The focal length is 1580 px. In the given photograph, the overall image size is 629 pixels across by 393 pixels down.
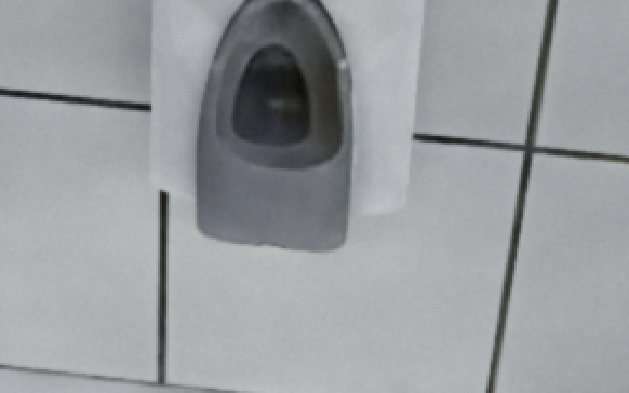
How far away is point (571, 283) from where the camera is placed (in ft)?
2.997

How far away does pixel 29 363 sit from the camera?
0.991 metres

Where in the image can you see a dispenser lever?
[264,193]

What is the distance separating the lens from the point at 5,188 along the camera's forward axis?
0.918 meters

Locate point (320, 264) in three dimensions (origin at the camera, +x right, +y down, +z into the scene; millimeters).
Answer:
(4, 40, 925)

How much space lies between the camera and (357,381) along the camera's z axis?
971 millimetres

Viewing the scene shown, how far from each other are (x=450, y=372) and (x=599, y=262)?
12.0cm

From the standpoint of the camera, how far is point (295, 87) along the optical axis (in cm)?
73.3

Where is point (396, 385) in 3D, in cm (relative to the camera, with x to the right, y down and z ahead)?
(5.0, 11.6, 97.0)

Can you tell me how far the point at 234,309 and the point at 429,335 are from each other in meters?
0.117

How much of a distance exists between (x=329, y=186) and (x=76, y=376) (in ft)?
0.994

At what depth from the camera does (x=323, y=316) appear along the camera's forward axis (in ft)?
3.103

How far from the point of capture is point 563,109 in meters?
0.850

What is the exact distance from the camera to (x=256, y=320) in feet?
3.127
